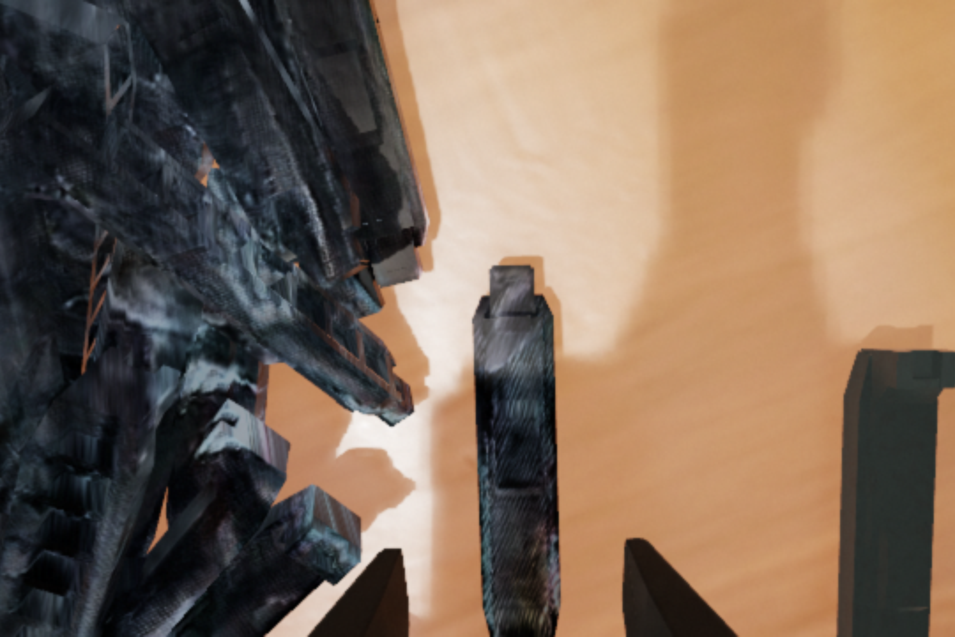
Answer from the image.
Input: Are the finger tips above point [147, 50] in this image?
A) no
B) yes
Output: A)
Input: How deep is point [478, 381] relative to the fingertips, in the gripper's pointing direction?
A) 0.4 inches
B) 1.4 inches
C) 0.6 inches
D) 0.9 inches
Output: B)
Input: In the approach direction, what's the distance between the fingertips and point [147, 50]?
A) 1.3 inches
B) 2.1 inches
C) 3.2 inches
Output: B)
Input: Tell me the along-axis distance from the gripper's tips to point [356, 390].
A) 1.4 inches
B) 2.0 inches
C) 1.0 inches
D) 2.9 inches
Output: C)
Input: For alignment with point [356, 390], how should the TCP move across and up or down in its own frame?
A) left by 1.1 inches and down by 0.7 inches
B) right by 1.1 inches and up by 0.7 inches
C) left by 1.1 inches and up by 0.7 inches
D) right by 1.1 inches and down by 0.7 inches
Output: C)
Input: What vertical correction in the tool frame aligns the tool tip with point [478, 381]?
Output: up by 0.5 inches
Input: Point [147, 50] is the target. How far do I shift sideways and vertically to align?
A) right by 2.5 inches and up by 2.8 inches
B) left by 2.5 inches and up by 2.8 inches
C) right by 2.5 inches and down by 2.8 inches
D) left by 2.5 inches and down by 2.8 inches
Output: B)
